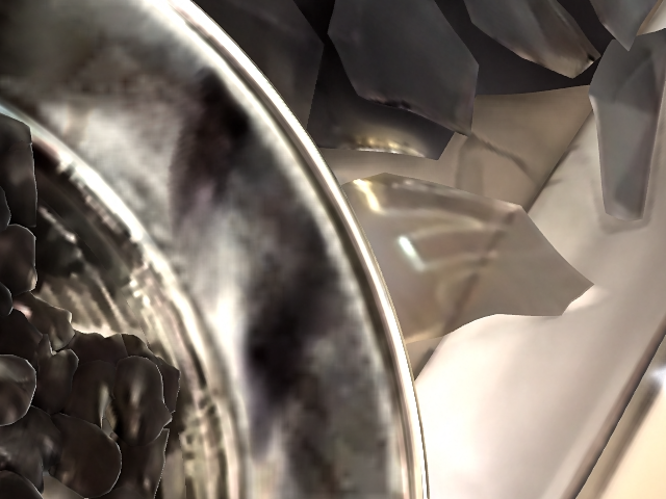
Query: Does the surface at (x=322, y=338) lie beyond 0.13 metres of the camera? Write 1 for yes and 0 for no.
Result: 1
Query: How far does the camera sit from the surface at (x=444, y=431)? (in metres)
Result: 0.359
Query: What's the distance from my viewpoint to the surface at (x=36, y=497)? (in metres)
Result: 0.305
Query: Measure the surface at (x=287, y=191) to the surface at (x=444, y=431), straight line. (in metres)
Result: 0.074
